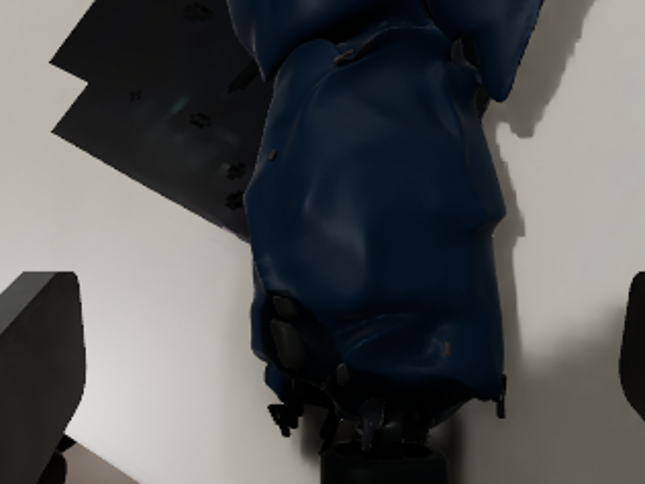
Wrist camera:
Let me know the depth of the spot at pixel (331, 331). Report lengths in mm. Answer: 160 mm
Of the spot at pixel (156, 386) and the spot at pixel (509, 62), which sits deeper in the scene? Answer: the spot at pixel (156, 386)
I want the one farther from the camera, the spot at pixel (631, 52) or the spot at pixel (450, 176). Answer: the spot at pixel (631, 52)
Distance of the spot at pixel (623, 297) from the lens, in mm? Answer: 208 mm
How far is it from the spot at pixel (509, 62) over to the spot at pixel (450, 176), in mm? Answer: 39 mm
I want to know how far the spot at pixel (554, 391) is from the camera. Report lengths in mm. Answer: 202 mm
